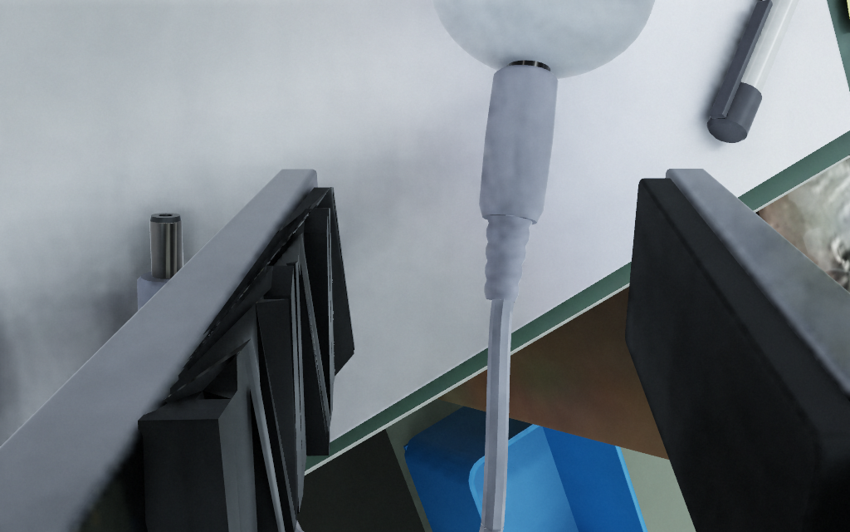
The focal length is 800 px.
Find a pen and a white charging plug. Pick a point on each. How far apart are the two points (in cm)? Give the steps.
Pen: at (727, 128), depth ≈ 22.8 cm
White charging plug: at (516, 155), depth ≈ 12.4 cm
Offset in the image plane ≈ 7.5 cm
Depth offset = 22.8 - 12.4 = 10.4 cm
Total distance = √(offset in the image plane² + depth offset²) = √(7.5² + 10.4²) = 12.8 cm
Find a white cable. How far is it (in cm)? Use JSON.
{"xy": [496, 411], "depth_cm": 12.2}
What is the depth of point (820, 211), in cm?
51.5
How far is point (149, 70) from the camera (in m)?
0.15
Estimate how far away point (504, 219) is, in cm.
12.5
